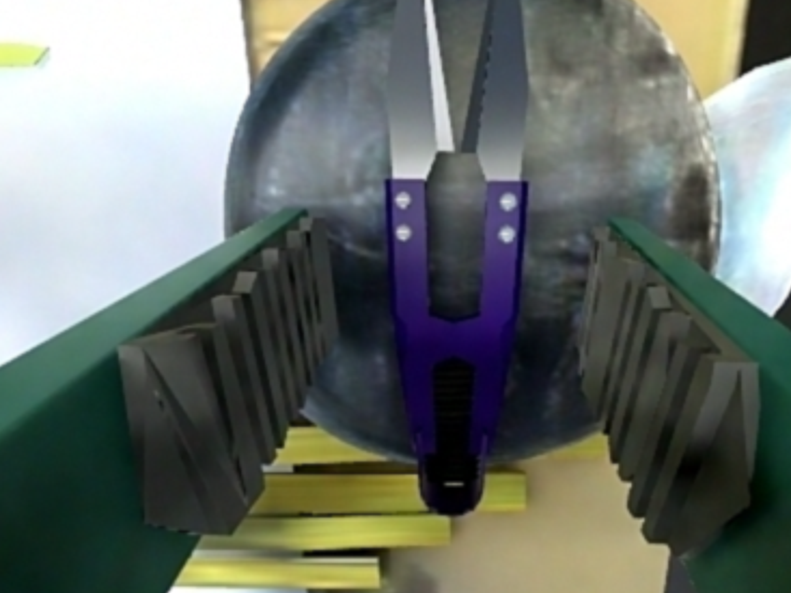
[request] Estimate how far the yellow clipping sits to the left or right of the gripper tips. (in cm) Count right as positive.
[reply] -13.5
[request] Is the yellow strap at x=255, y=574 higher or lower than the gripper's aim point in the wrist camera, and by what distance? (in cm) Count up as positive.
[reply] -14.4
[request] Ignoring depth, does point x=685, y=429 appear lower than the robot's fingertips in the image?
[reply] yes
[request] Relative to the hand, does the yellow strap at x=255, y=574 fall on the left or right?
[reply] left
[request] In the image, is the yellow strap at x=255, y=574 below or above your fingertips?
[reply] below
